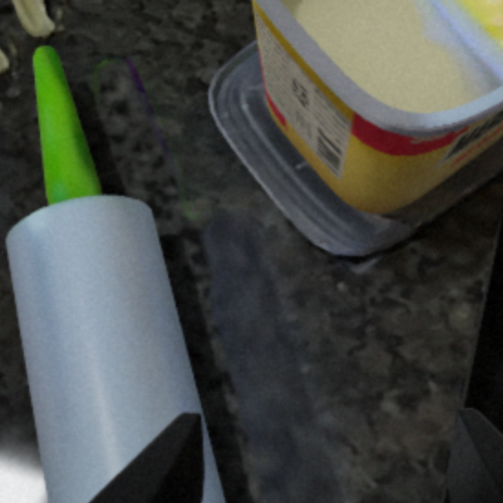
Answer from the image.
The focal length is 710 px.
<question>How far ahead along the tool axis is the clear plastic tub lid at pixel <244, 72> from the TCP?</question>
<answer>21.6cm</answer>
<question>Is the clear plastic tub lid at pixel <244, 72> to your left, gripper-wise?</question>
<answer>yes</answer>
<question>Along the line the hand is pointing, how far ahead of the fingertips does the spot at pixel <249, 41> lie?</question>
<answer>23.1cm</answer>
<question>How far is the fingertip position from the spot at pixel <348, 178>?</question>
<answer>15.8cm</answer>
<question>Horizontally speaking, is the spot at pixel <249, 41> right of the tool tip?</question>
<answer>no</answer>
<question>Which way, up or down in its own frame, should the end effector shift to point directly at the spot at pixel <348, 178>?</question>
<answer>down</answer>
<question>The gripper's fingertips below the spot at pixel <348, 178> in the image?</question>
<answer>yes</answer>
